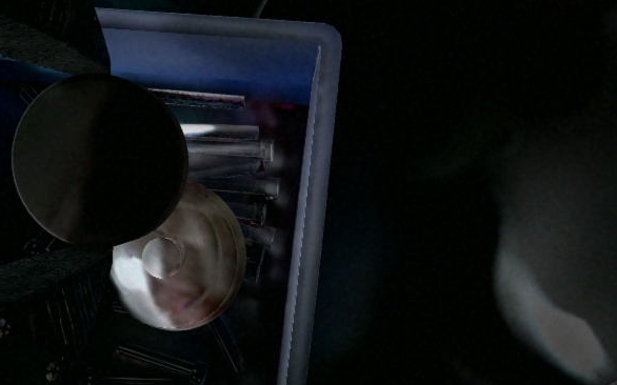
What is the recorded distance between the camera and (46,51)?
0.511ft

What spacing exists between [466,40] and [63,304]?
228 mm

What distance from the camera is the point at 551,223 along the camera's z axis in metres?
0.29

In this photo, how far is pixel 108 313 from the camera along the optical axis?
306mm

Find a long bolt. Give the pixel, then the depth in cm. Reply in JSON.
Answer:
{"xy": [128, 351], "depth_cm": 30.0}

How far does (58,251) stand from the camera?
0.593ft

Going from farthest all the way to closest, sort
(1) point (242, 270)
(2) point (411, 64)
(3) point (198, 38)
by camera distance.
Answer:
(2) point (411, 64) > (1) point (242, 270) > (3) point (198, 38)

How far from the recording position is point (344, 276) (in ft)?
0.99

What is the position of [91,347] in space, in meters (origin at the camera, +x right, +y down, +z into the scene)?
(-0.115, 0.082, 0.307)

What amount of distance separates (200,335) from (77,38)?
0.19 m

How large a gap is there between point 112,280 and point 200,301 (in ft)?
0.15

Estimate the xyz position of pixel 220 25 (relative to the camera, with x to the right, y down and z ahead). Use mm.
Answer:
(-35, -67, 231)

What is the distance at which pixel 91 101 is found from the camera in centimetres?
18.1

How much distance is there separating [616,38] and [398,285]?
0.16 metres

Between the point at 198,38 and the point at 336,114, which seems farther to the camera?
the point at 336,114

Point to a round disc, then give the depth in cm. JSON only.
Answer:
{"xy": [113, 166], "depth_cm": 18.1}

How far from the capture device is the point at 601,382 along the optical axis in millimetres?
291

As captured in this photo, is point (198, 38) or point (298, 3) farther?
point (298, 3)

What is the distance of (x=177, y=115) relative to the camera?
0.30 m
